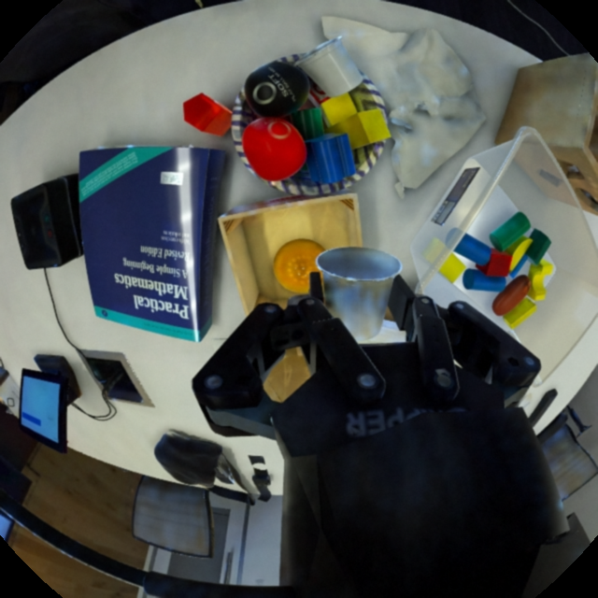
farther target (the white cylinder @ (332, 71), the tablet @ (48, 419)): The tablet.
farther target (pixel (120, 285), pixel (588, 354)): Pixel (588, 354).
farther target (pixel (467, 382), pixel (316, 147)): Pixel (316, 147).
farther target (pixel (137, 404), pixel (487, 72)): Pixel (137, 404).
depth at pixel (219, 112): 185 millimeters.
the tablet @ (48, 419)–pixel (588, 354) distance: 1407 millimeters.
